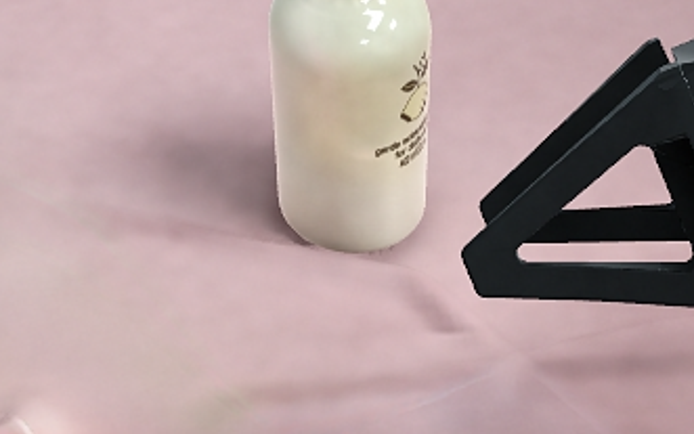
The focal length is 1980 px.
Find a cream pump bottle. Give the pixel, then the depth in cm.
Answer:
(357, 141), 85.6 cm

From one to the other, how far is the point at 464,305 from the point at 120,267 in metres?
0.158

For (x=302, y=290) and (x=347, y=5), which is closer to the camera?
(x=347, y=5)

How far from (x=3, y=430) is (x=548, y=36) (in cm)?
37.4

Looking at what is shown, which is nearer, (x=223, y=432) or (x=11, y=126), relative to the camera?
(x=223, y=432)

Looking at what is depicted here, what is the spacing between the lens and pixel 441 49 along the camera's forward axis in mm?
1019

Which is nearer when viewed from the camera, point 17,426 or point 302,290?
point 17,426

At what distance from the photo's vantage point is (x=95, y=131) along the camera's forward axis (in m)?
0.976

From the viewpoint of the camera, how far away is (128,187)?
94.3 centimetres

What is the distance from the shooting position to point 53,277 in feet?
2.935

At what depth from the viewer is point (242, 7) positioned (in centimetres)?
105.1

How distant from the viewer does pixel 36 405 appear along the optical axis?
0.824 metres

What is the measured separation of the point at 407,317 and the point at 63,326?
15.2 cm

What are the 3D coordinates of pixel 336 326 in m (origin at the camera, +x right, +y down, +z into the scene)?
(-0.005, 0.048, 0.870)

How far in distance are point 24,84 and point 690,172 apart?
21.34 inches

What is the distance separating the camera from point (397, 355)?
0.856 m

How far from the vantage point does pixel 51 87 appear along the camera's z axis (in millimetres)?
1004

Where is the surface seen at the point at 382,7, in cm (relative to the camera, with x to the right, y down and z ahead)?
(1.5, -8.8, 83.3)
